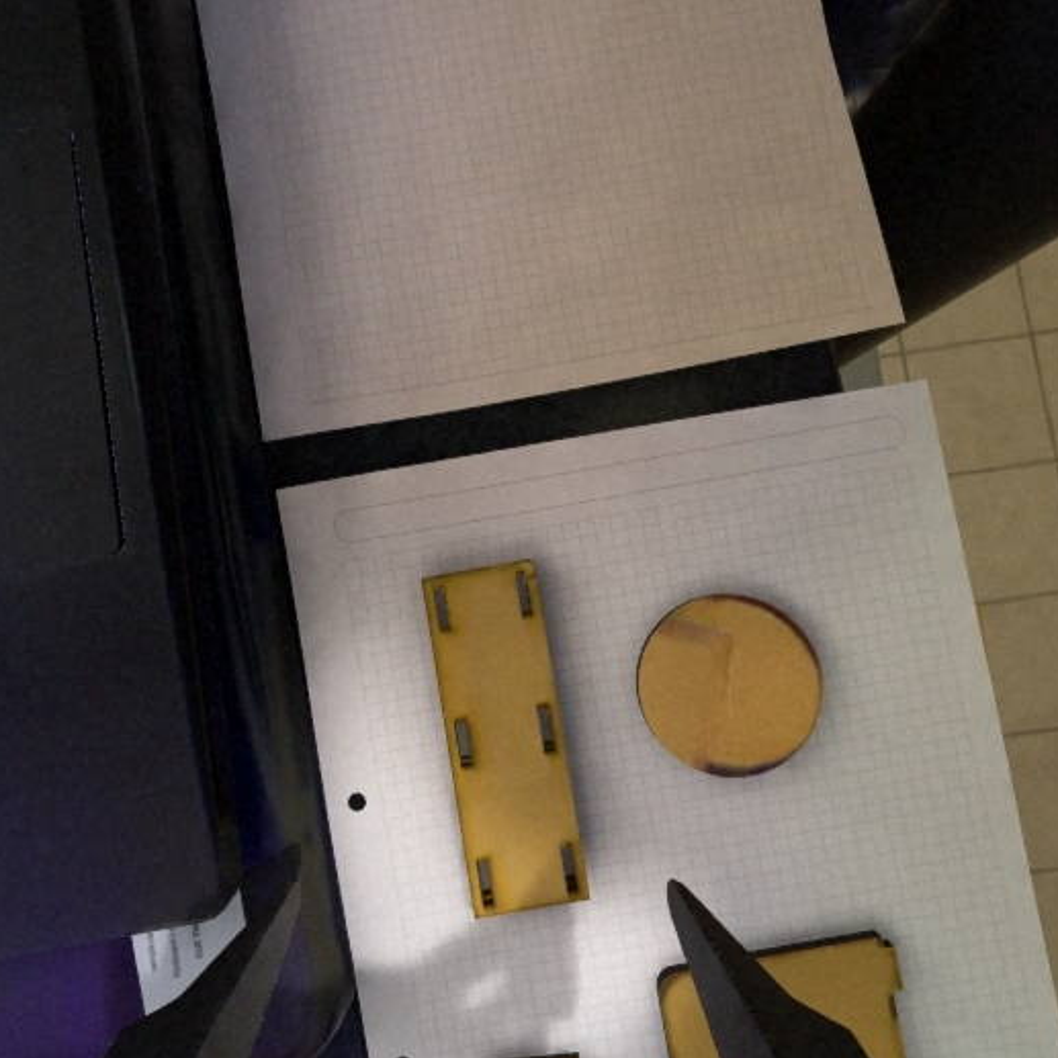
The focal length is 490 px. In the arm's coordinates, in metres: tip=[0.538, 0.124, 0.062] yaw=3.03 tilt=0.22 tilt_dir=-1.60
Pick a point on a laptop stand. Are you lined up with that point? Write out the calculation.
Laptop stand: pixel (234, 477)
Where the gripper would land: (485, 797)
Offset right in the picture ≈ -0.074 m
Offset up in the picture ≈ 0.096 m
Picture right, in the arm's axes = (cos(yaw), sin(yaw)) = (cos(3.03), sin(3.03)) = (-0.994, 0.111)
Picture up, in the arm's axes = (-sin(yaw), cos(yaw)) = (-0.111, -0.994)
Move = offset right × picture right + offset up × picture up = -0.074 × (-0.994, 0.111) + 0.096 × (-0.111, -0.994) = (0.063, -0.104) m
Target = tip + move = (0.538, 0.124) + (0.063, -0.104) = (0.601, 0.020) m
Length of the move = √(0.063² + (-0.104)²) = 0.122 m
Lined up (within 0.02 m)? 0.122 ≥ 0.02, so no
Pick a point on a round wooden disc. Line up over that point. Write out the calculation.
Round wooden disc: pixel (727, 653)
Where the gripper would land: (485, 797)
Offset right in the picture ≈ 0.075 m
Offset up in the picture ≈ 0.043 m
Picture right, in the arm's axes = (cos(yaw), sin(yaw)) = (cos(3.03), sin(3.03)) = (-0.994, 0.111)
Picture up, in the arm's axes = (-sin(yaw), cos(yaw)) = (-0.111, -0.994)
Move = offset right × picture right + offset up × picture up = 0.075 × (-0.994, 0.111) + 0.043 × (-0.111, -0.994) = (-0.079, -0.034) m
Target = tip + move = (0.538, 0.124) + (-0.079, -0.034) = (0.459, 0.090) m
Length of the move = √((-0.079)² + (-0.034)²) = 0.086 m
Lined up before moving (within 0.02 m)? 0.086 ≥ 0.02, so no
